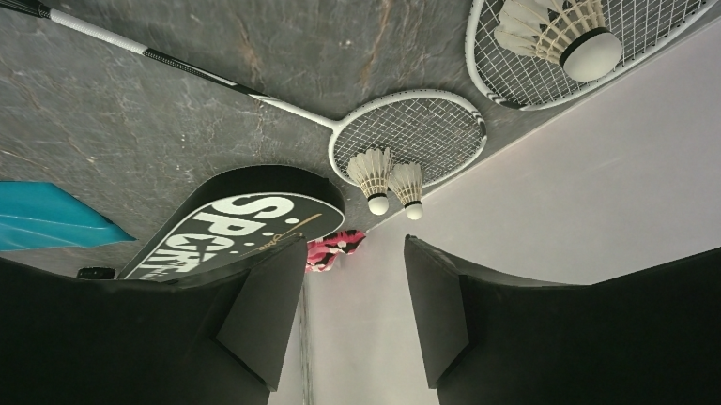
(1) Relative to the camera, is the teal cloth at pixel (35, 214) farther off than the badminton racket at pixel (125, 42)? True or false?
Solution: true
(2) how far away is the white shuttlecock at pixel (600, 42) from the camera in this shot
Use mm. Write numbers in words.
Solution: one hundred forty-two millimetres
(3) Let me know the depth of the spot at (274, 21). Use mm. Write numbers in words.
Solution: one hundred seventy-one millimetres
(4) Is the spot at (442, 177) in front of the spot at (160, 42), as seen from the camera? True or false?
Solution: false
